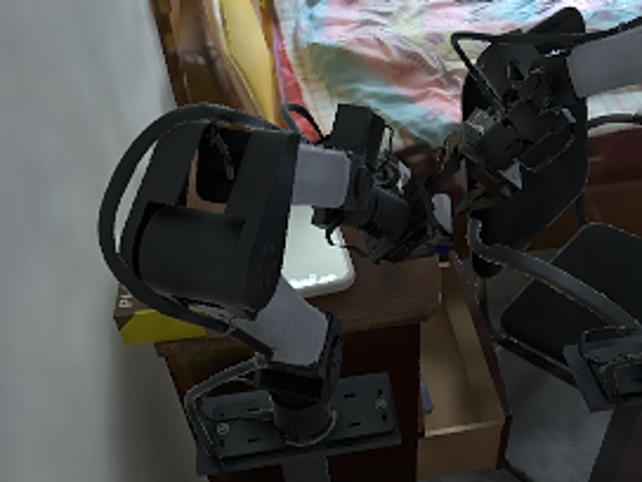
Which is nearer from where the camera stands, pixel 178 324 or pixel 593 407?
pixel 593 407

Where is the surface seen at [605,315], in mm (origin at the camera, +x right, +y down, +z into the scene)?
(429, 113, 998)

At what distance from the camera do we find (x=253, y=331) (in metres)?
0.57

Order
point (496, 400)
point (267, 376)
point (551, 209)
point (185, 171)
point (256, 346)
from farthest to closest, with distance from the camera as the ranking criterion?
point (551, 209) > point (496, 400) > point (267, 376) > point (256, 346) > point (185, 171)

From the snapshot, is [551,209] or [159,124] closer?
[159,124]

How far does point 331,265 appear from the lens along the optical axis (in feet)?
3.20

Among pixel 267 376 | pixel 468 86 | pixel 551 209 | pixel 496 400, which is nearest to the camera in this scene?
pixel 267 376

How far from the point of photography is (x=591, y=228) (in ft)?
4.99

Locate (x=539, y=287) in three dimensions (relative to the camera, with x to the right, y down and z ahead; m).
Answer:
(0.454, 0.096, 1.398)

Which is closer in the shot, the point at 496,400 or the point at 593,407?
the point at 593,407

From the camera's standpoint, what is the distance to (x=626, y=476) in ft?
3.06

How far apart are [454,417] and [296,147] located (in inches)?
39.04

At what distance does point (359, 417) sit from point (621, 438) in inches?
15.25

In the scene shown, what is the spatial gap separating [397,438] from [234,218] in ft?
1.30

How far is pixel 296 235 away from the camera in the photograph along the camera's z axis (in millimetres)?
1032

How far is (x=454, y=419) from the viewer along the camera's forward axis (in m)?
1.34

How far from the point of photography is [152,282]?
480 millimetres

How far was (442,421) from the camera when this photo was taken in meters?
1.34

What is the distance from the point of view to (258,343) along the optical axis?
0.57 metres

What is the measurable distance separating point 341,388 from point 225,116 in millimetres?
427

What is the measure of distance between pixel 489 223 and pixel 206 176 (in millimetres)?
809

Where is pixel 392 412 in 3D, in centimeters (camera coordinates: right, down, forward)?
(8.3, 19.8, 78.9)

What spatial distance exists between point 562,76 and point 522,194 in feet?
1.93
